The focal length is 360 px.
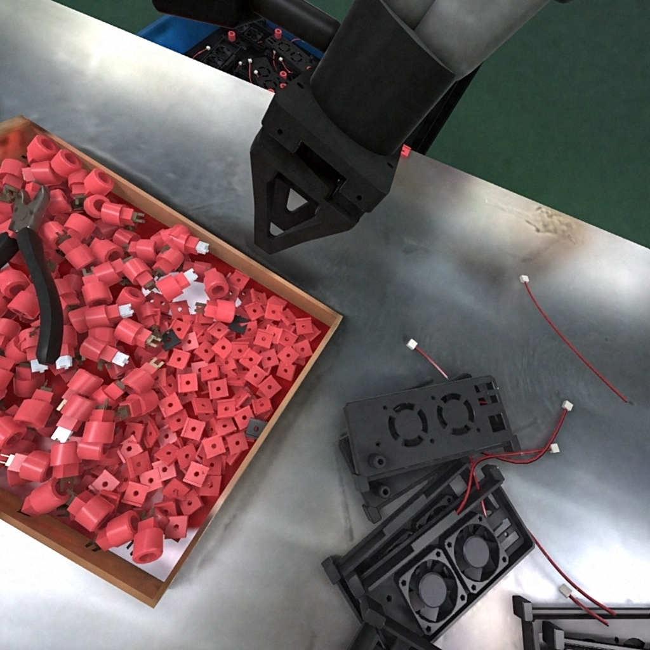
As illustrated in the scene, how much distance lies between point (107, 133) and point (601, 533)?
0.58 metres

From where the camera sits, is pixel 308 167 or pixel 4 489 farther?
pixel 4 489

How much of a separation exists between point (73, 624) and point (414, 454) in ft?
0.83

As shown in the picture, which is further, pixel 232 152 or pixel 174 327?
pixel 232 152

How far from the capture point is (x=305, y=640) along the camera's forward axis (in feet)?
0.82

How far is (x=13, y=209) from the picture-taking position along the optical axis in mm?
268

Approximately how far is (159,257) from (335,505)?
24.0 centimetres

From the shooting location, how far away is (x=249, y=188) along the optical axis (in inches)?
13.79

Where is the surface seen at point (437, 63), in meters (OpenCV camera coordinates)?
(0.046, -0.108, 0.147)

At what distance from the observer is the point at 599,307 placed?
0.40 m

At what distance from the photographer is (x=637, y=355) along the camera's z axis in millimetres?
387

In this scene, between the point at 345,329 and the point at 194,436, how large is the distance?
0.15 meters

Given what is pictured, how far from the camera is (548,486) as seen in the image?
0.32 m

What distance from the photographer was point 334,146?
15.8cm

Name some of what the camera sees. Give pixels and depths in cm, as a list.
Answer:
- fan housing [368, 642]: 21.3 cm
- black plastic housing [473, 438]: 28.8 cm
- black handled cutting pliers [37, 266]: 23.8 cm

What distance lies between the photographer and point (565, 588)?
0.962 feet

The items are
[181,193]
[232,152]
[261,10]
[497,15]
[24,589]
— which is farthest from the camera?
[232,152]

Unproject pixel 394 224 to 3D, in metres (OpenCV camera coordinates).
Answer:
(0.073, -0.106, 0.373)
